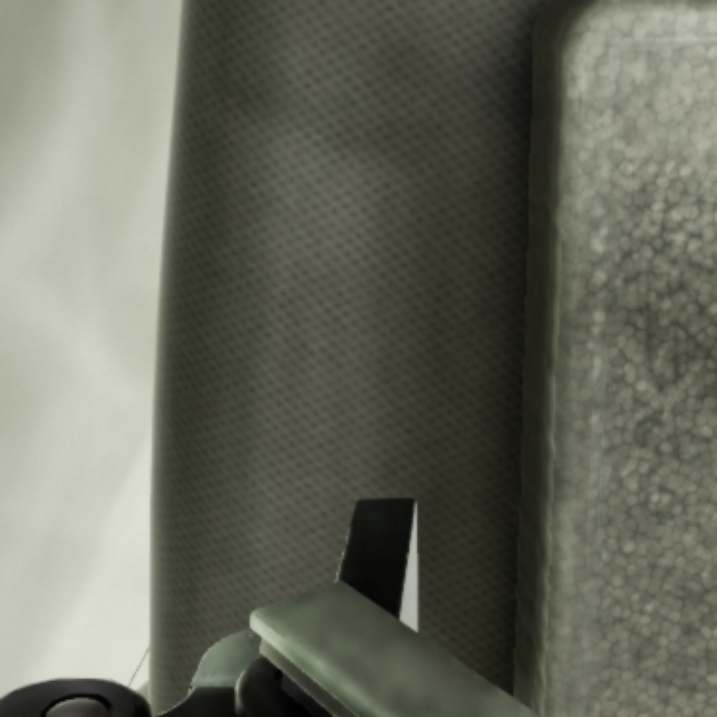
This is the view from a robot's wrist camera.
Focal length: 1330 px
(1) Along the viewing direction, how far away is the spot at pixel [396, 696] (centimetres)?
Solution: 10.0 cm.
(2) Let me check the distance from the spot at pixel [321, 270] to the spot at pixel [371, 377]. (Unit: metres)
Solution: 0.020 m.
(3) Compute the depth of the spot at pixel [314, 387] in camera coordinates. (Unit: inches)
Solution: 8.6 in.
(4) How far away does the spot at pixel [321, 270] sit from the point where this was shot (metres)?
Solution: 0.212 m.
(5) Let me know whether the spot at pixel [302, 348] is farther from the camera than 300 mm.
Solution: No.
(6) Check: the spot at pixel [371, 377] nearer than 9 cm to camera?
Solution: No.
